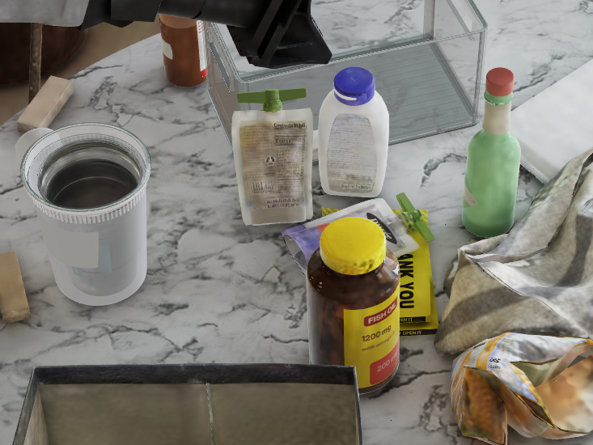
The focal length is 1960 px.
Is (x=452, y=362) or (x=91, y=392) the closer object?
(x=91, y=392)

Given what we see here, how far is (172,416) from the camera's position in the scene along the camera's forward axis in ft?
5.423

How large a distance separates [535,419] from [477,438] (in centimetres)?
6.1

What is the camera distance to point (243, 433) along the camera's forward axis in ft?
5.467

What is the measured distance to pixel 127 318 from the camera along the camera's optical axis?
1.806m

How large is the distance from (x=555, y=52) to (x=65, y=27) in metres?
1.289

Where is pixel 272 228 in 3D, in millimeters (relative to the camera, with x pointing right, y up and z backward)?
(-23, -6, -1884)

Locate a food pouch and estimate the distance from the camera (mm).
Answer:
(274,155), 1848 mm

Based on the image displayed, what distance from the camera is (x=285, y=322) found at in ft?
5.899

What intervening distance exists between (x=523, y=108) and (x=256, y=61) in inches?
13.30

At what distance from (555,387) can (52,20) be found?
0.530 metres

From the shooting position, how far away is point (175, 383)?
5.330ft

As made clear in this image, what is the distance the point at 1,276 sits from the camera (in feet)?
5.995

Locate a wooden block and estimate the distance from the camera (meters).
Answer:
(37, 112), 1.989 meters

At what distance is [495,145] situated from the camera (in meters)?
1.798

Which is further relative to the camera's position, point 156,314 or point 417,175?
point 417,175

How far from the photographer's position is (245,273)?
184.3 cm

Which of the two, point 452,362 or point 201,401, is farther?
point 452,362

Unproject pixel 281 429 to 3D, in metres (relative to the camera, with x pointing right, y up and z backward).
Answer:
(-0.013, -0.176, -1.662)

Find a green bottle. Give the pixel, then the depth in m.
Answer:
(497, 146), 1.798 m
